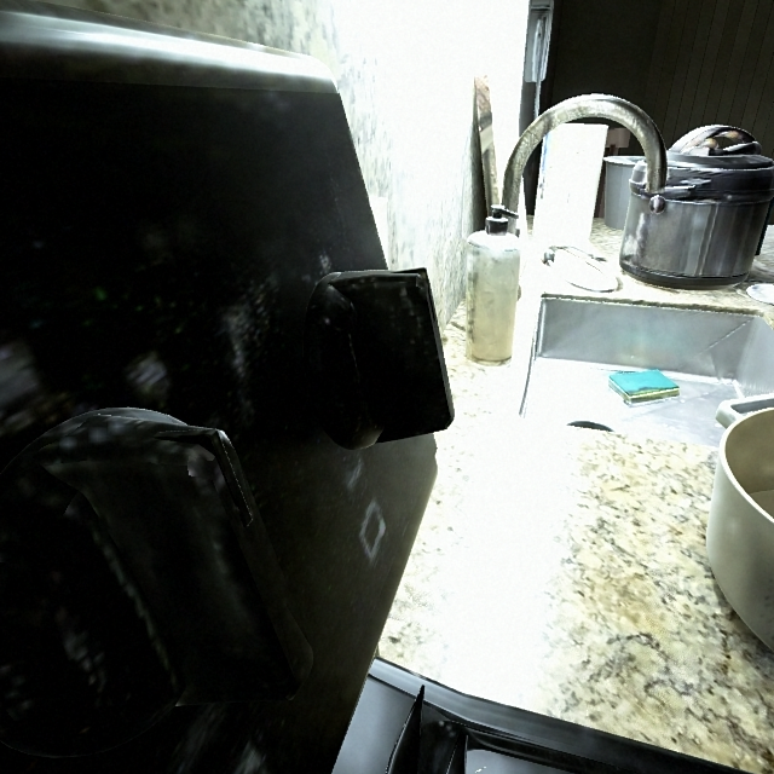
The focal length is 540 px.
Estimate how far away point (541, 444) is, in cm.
59.6
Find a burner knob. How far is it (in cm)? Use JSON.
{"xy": [375, 374], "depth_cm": 13.1}
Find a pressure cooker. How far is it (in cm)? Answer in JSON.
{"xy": [694, 219], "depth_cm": 100.7}
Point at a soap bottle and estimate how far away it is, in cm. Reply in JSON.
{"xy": [492, 317], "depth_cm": 73.4}
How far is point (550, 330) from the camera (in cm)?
110.6
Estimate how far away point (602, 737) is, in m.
0.260
